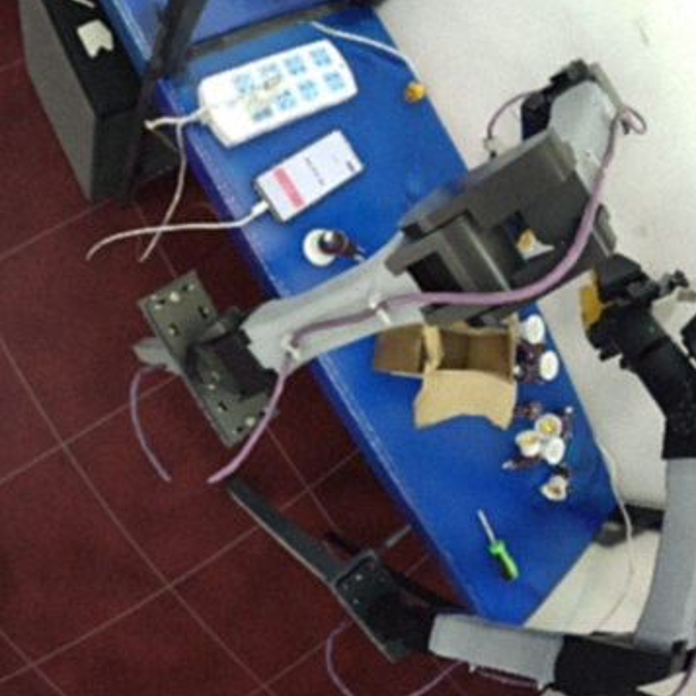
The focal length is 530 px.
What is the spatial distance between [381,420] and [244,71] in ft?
1.72

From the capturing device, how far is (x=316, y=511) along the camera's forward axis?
1581 mm

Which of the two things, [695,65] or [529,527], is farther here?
[529,527]

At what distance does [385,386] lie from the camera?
0.77 m

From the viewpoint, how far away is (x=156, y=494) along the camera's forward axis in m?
1.36

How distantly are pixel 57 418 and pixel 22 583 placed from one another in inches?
19.58

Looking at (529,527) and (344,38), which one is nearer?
(344,38)

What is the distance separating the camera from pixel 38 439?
3.981 ft

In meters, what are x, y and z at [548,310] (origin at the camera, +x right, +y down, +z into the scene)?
(0.360, -0.055, 0.914)

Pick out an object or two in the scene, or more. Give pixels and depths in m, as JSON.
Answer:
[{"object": "phone", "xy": [318, 158], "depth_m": 0.711}]

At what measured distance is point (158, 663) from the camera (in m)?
1.35

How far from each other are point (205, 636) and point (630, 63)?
1.69 meters

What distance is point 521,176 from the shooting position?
30.3cm

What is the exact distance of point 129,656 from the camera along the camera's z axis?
4.310 feet

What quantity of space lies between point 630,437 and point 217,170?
0.87m

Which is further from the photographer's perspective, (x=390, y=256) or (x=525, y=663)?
(x=525, y=663)

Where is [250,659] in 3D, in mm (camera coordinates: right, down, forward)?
(-278, 1000, 1483)

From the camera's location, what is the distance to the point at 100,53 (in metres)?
0.71
